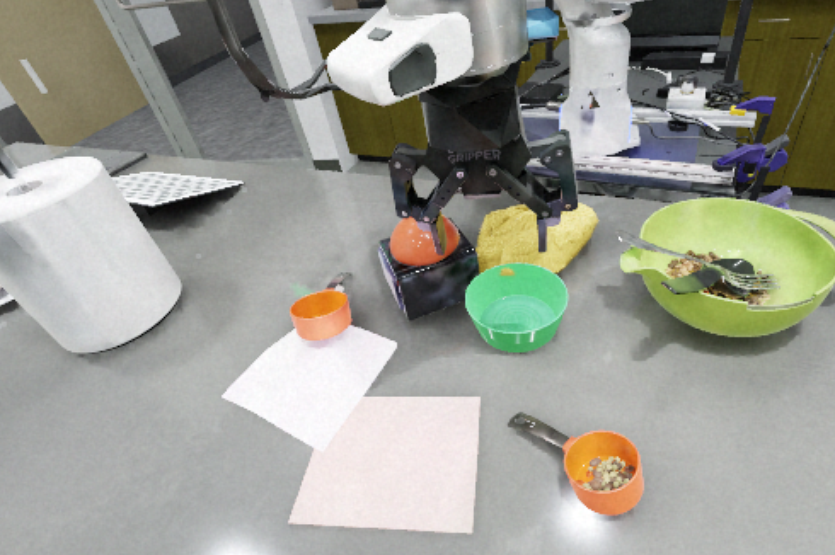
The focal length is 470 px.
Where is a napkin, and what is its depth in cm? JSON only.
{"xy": [377, 486], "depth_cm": 44.0}
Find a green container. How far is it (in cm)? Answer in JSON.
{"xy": [496, 305], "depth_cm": 60.2}
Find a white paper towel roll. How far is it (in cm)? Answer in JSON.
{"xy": [34, 256], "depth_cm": 53.6}
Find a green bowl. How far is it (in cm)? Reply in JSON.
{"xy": [803, 264], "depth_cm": 52.3}
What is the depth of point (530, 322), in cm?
57.0
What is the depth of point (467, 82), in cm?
30.0
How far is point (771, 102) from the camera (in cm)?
98.5
